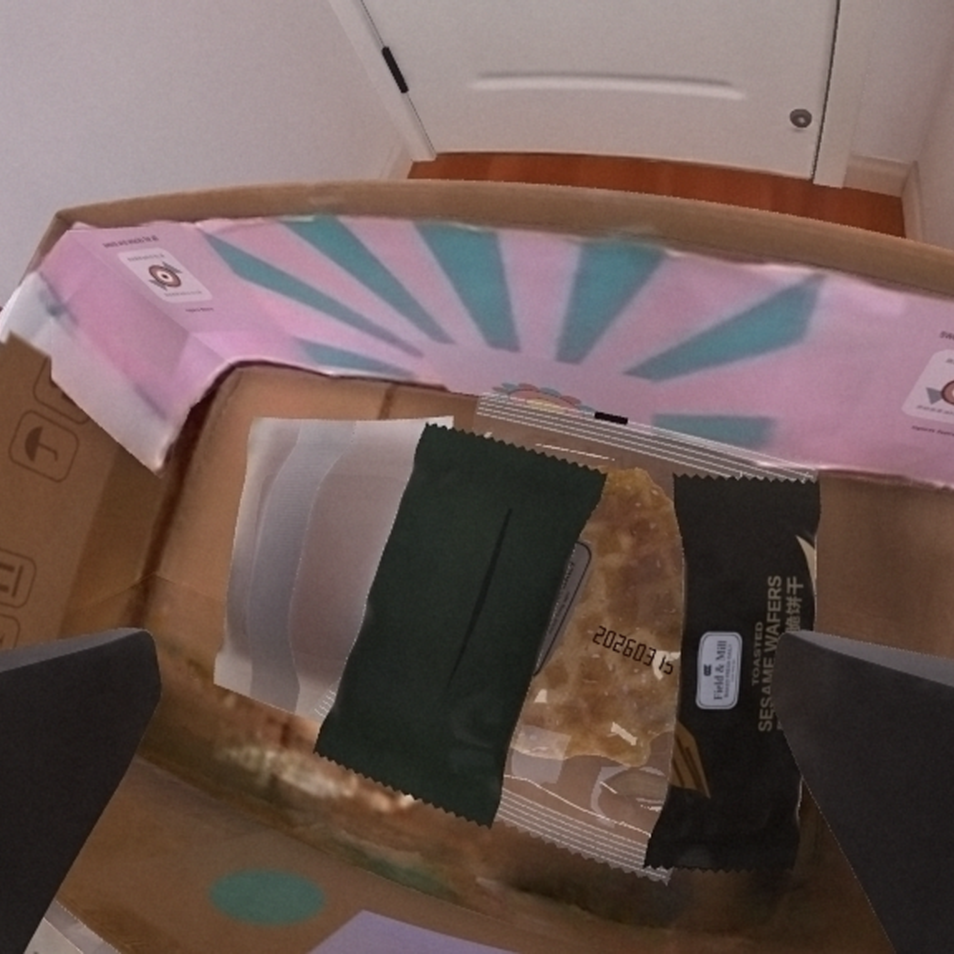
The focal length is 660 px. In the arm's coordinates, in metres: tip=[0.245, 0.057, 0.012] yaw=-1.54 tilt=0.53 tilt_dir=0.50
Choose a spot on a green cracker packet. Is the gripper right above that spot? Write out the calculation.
Green cracker packet: at (443, 681)
Going straight down, the gripper lands at: (555, 687)
Offset right in the image ≈ -0.025 m
Offset up in the image ≈ 0.002 m
Image right, in the arm's axes = (cos(yaw), sin(yaw)) = (cos(-1.54), sin(-1.54)) = (0.031, -1.000)
Image up, in the arm's axes = (-sin(yaw), cos(yaw)) = (1.000, 0.031)
Move = offset right × image right + offset up × image up = -0.025 × (0.031, -1.000) + 0.002 × (1.000, 0.031) = (0.001, 0.025) m
New position = tip + move = (0.245, 0.057) + (0.001, 0.025) = (0.246, 0.082) m
Length of the move = √(0.001² + 0.025²) = 0.025 m
Lined up (within 0.02 m)? 0.025 ≥ 0.02, so no
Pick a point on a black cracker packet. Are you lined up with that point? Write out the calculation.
Black cracker packet: at (727, 539)
Going straight down, the gripper lands at: (555, 687)
Offset right in the image ≈ 0.044 m
Offset up in the image ≈ 0.033 m
Image right, in the arm's axes = (cos(yaw), sin(yaw)) = (cos(-1.54), sin(-1.54)) = (0.031, -1.000)
Image up, in the arm's axes = (-sin(yaw), cos(yaw)) = (1.000, 0.031)
Move = offset right × image right + offset up × image up = 0.044 × (0.031, -1.000) + 0.033 × (1.000, 0.031) = (0.034, -0.043) m
New position = tip + move = (0.245, 0.057) + (0.034, -0.043) = (0.279, 0.014) m
Length of the move = √(0.034² + (-0.043)²) = 0.055 m
Lined up (within 0.02 m)? 0.055 ≥ 0.02, so no
